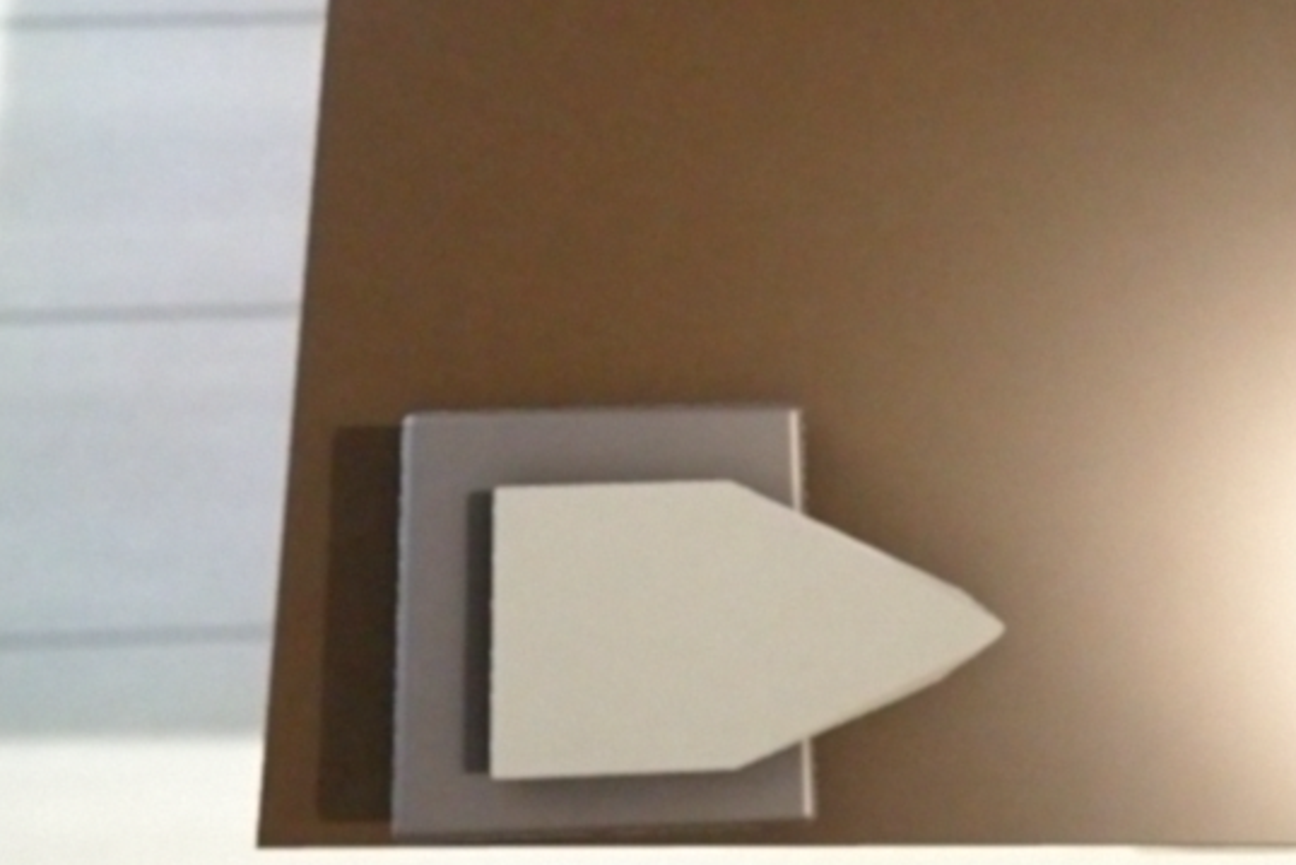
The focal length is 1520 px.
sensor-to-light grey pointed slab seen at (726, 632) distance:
13.9 inches
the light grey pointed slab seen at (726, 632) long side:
4.6 inches
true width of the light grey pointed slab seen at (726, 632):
2.4 inches
